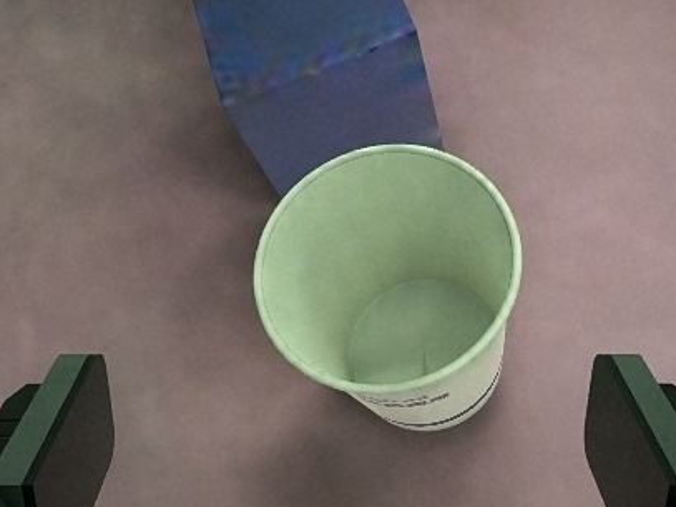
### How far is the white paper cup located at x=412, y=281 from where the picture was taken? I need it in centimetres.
31.6

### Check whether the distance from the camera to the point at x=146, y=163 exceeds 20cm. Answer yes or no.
Yes.

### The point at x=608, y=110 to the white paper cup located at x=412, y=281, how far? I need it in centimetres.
10.4

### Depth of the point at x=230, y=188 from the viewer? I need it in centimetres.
36.2

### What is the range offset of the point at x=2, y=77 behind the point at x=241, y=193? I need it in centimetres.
5.9

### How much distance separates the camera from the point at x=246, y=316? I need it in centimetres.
33.5

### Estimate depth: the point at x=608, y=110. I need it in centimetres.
33.6

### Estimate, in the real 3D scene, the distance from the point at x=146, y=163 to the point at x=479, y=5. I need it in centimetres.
15.8

